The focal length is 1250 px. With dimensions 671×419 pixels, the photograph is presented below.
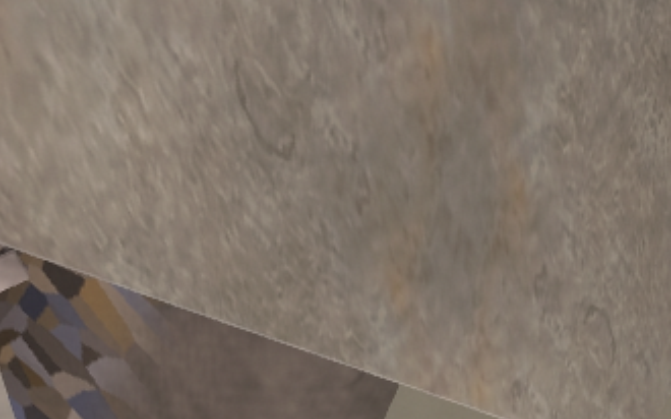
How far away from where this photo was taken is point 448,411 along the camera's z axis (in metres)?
1.809

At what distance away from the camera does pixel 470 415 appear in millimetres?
1770

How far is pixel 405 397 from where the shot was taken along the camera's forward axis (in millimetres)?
1891

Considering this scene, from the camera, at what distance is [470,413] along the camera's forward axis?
1770mm
